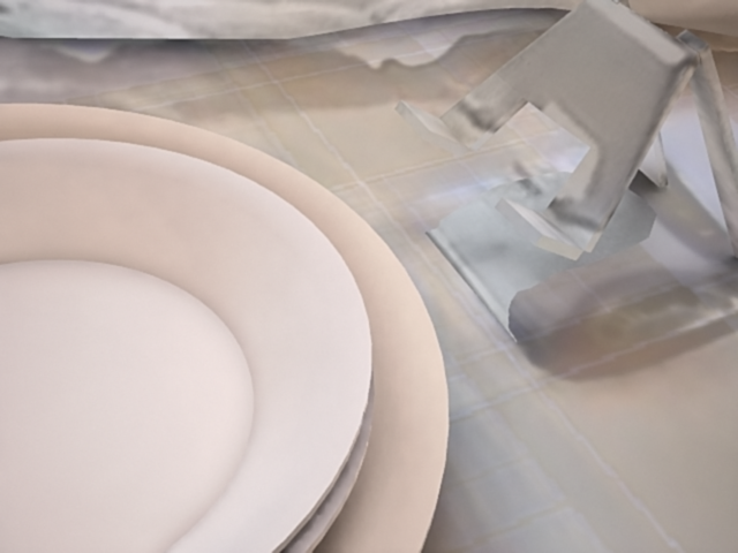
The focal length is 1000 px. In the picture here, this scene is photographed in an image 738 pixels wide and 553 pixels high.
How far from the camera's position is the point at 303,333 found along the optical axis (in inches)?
8.03

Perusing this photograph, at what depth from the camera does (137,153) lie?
23.9 centimetres

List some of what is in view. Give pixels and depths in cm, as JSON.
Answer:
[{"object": "grey stand", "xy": [534, 233], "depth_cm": 22.3}]

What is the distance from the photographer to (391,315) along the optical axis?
0.22 metres

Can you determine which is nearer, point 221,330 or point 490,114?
point 221,330

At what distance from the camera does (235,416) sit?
202 mm

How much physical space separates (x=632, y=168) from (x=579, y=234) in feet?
0.06

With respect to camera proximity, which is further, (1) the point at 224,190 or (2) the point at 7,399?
(1) the point at 224,190

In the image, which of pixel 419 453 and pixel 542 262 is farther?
pixel 542 262

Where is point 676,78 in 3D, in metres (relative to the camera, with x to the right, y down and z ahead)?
(0.068, -0.044, 0.220)

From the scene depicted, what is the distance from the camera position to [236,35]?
0.34 metres

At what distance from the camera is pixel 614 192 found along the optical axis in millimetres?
228

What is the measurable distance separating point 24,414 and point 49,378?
0.01 m

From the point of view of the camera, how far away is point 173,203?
0.766 ft

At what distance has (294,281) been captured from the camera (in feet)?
0.70

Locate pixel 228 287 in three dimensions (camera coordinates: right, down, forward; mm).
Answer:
(-32, 2, 224)

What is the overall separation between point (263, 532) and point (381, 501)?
0.03 meters
